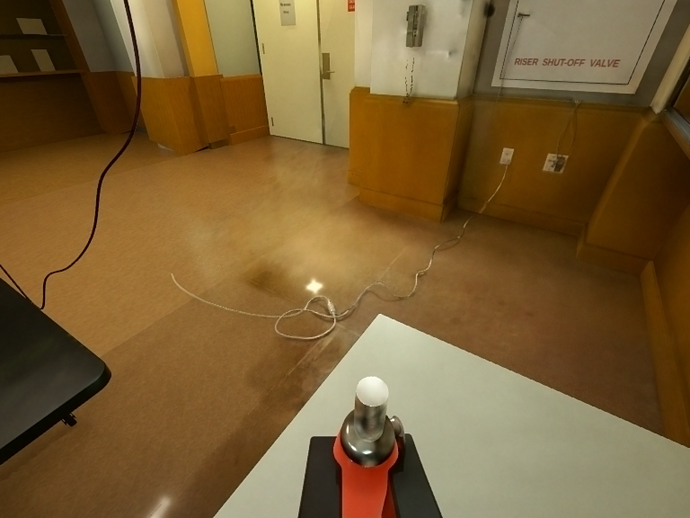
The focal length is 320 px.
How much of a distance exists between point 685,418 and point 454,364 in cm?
121.7

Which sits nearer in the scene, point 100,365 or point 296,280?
point 100,365

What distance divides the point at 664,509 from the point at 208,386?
1.341 m

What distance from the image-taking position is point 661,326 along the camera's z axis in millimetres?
1415

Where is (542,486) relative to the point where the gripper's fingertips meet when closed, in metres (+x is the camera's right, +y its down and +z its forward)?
(0.202, 0.185, 0.257)

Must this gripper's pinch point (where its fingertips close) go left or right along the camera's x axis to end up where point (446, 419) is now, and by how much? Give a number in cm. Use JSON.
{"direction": "right", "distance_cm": 12.1}

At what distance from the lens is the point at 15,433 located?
12.16 inches

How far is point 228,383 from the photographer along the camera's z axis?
4.280ft

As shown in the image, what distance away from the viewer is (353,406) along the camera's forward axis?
15.95 inches

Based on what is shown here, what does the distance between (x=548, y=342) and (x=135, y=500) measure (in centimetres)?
170.1

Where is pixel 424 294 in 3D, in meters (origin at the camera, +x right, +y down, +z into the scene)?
(0.440, 0.197, 1.756)

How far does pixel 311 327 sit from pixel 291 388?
13.09 inches

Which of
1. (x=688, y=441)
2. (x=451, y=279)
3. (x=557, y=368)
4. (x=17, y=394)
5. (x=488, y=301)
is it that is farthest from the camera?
(x=451, y=279)

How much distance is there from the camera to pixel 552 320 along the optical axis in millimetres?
1584

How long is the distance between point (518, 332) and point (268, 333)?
1.205 meters

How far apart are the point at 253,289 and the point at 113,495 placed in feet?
3.327

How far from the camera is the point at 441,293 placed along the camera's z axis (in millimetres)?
1761

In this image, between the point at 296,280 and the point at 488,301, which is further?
the point at 296,280

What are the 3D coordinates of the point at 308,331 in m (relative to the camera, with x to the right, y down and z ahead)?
(-0.176, 0.351, 1.537)

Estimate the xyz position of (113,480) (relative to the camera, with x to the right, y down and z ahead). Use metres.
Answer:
(-0.742, 0.710, 1.017)

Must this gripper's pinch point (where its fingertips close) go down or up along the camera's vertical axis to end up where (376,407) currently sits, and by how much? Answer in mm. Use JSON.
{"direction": "up", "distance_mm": 27}

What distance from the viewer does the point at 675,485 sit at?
330 millimetres

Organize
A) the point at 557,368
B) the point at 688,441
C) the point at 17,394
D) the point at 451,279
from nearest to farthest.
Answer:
the point at 17,394, the point at 688,441, the point at 557,368, the point at 451,279

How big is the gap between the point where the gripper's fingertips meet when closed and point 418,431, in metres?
0.351

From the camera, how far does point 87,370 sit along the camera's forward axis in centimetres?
36.8

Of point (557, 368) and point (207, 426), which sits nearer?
point (207, 426)

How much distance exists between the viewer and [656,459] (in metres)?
0.350
